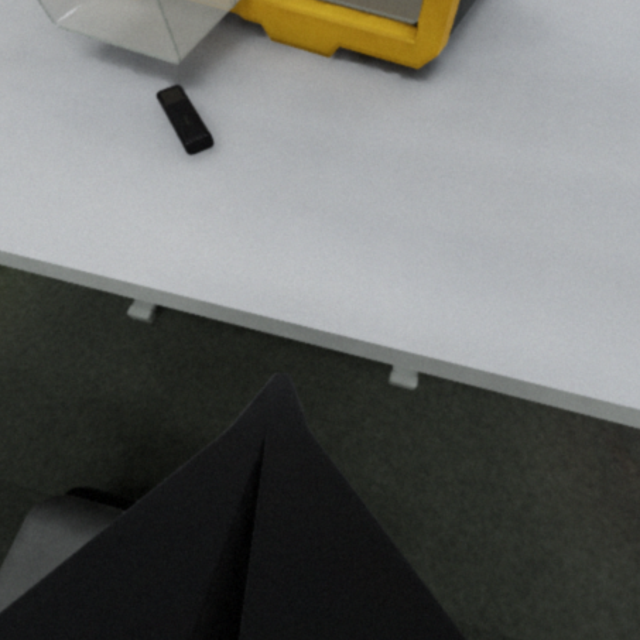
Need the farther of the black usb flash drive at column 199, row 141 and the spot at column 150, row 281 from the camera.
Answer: the black usb flash drive at column 199, row 141
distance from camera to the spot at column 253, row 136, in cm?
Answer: 21.0cm
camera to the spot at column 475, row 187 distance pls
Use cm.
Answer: 19.1cm
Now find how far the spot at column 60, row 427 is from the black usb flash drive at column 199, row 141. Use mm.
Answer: 859mm
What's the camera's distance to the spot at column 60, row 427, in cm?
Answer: 75.7cm
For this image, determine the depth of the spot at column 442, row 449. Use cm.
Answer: 73.6cm
